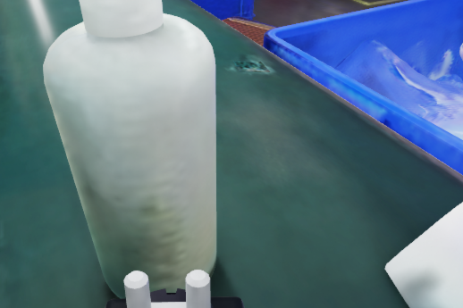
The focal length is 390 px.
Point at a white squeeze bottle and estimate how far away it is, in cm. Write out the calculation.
Location: (122, 175)
Edge pixels: (68, 163), (216, 148)
Apparent span = sqrt((216 - 68)^2 + (163 - 148)^2) = 149 px
True span: about 6.8 cm
Distance from the camera = focal length * true span / apparent span = 390 * 6.8 / 149 = 17.8 cm
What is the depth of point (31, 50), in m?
0.580
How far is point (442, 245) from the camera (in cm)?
20.7
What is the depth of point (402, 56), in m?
0.859
